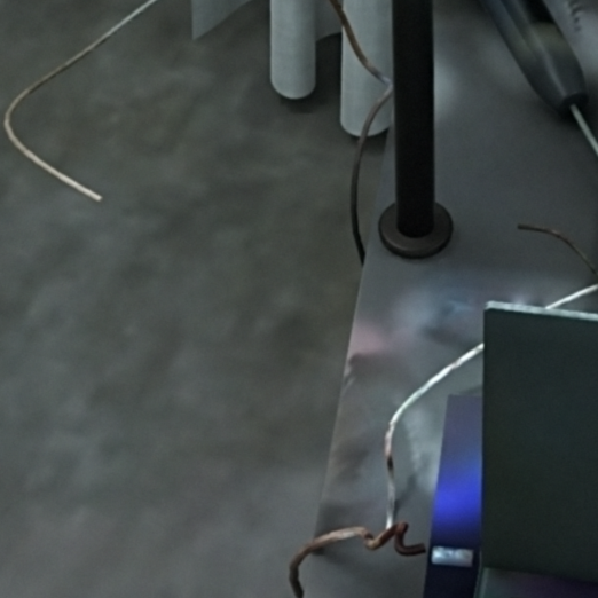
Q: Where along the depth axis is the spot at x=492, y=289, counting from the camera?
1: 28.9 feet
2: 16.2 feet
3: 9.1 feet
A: 3
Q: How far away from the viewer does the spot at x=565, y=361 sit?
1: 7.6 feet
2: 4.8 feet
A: 1
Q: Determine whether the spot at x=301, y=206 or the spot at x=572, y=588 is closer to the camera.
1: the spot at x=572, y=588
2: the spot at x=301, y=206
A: 1
